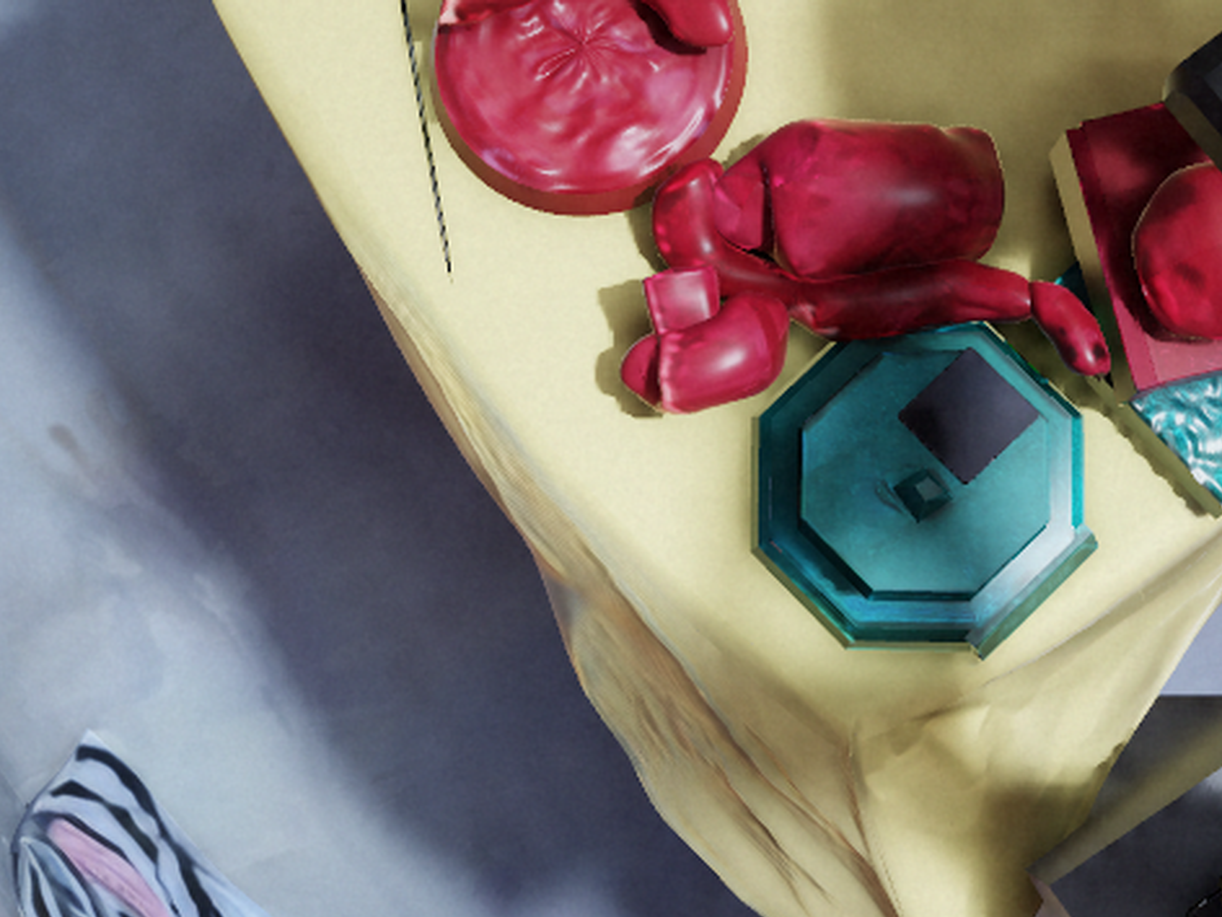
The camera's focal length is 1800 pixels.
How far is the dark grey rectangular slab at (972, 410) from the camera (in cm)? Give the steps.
Real span ≈ 4.2 cm
Opposite edges: (930, 453), (1004, 379)
Span in the image = sqrt((1004 - 930)^2 + (453 - 379)^2) = 105 px
Depth = focal length * real span / span in the image = 1800 * 4.2 / 105 = 72.0 cm
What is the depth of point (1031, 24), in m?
0.79
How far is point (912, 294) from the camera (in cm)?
76.0
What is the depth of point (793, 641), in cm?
77.3
